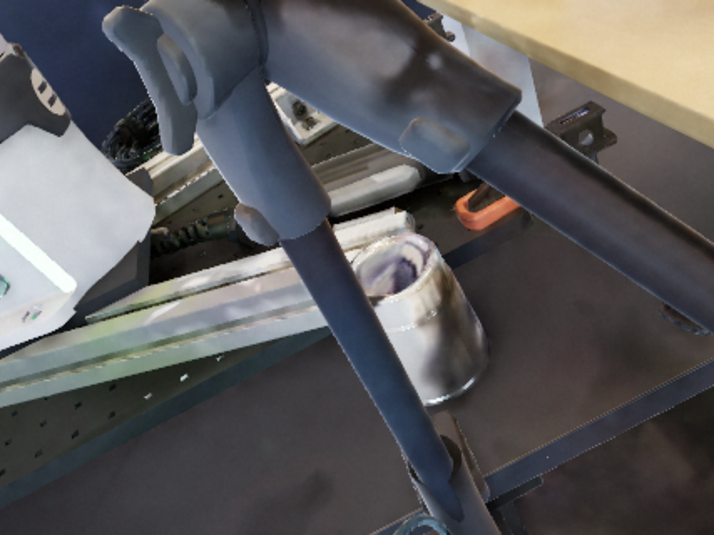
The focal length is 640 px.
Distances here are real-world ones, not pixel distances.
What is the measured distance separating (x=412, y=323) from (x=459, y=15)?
0.544 meters

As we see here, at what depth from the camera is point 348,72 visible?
12.1cm

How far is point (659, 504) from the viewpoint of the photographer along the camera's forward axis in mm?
1006

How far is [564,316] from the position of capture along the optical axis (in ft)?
1.102

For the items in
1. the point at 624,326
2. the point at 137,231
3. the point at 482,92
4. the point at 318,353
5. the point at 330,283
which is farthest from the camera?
the point at 137,231

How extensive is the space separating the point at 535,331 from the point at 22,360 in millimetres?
323

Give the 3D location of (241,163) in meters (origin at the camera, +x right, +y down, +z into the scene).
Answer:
(-0.027, -0.024, 0.147)

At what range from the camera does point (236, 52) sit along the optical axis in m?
0.123

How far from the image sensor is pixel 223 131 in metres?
0.142

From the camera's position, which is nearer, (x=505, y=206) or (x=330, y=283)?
(x=330, y=283)

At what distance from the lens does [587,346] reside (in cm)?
31.6

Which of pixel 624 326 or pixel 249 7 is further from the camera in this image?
pixel 624 326

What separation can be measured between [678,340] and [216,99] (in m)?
0.260

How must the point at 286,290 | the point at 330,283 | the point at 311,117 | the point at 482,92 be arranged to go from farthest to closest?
the point at 311,117 > the point at 286,290 > the point at 330,283 > the point at 482,92

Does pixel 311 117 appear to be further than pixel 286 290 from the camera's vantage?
Yes

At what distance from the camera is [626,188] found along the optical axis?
4.99 inches

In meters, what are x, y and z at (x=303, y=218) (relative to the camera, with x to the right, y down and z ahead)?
(-0.014, -0.013, 0.164)

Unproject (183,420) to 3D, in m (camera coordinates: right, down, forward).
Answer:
(-0.106, 0.093, 0.391)

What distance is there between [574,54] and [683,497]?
79.0 cm

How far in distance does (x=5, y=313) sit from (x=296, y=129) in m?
0.285

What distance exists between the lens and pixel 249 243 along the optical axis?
1.542ft

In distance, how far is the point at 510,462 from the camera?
287mm

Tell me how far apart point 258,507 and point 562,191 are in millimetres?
257
